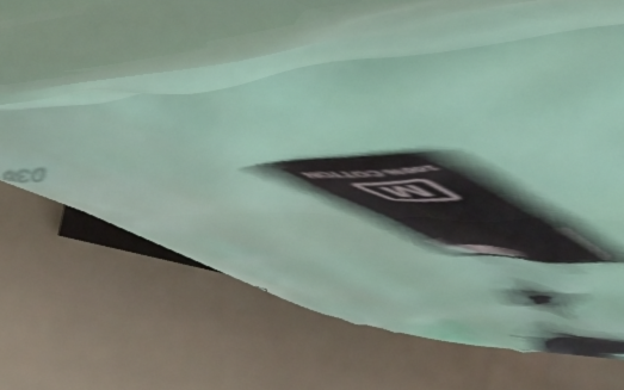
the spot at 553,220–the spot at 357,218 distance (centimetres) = 5.6
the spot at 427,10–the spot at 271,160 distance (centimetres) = 13.5
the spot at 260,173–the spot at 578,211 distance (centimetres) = 7.7
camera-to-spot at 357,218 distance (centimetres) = 29.2
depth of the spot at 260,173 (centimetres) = 26.0
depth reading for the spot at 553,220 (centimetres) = 26.2
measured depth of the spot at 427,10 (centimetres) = 11.5
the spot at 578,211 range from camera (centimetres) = 24.8
